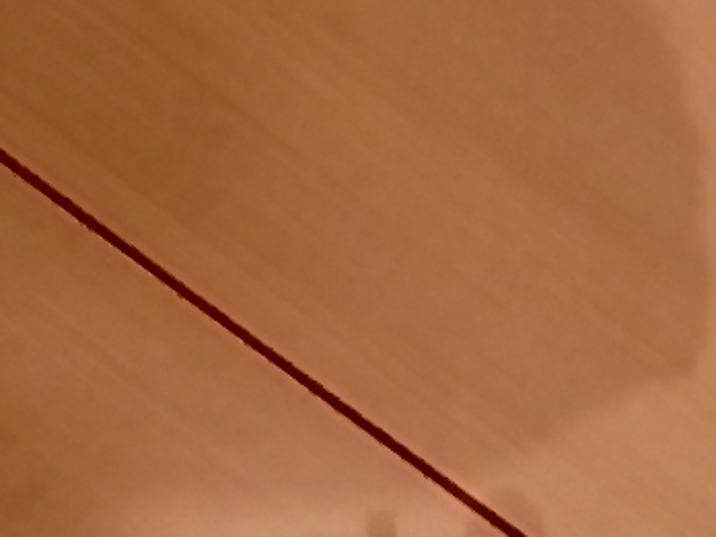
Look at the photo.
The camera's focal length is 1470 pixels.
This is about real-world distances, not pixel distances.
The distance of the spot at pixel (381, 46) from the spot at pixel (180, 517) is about 67 millimeters.
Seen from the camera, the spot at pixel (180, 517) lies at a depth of 191 millimeters.
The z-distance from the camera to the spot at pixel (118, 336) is 190 millimeters.
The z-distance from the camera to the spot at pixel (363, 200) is 192 millimeters.
